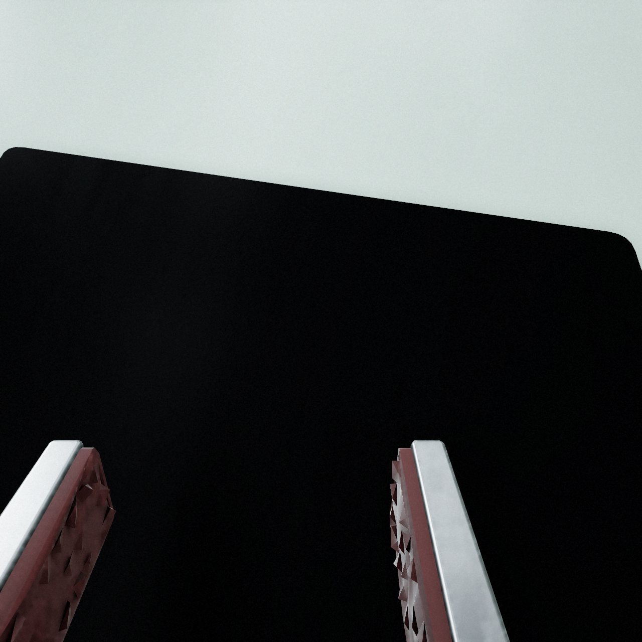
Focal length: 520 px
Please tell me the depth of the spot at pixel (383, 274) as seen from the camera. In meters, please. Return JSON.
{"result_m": 0.145}
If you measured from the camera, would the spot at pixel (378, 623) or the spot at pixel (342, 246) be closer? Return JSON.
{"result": "spot at pixel (378, 623)"}
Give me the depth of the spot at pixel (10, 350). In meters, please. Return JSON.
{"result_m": 0.134}
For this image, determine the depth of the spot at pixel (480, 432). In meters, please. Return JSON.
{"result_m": 0.124}
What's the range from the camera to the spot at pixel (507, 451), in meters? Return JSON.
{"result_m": 0.122}
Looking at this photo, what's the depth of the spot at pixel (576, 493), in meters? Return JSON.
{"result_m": 0.117}
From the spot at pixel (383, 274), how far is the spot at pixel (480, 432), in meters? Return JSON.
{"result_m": 0.049}
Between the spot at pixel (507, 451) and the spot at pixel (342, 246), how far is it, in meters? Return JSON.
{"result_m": 0.070}
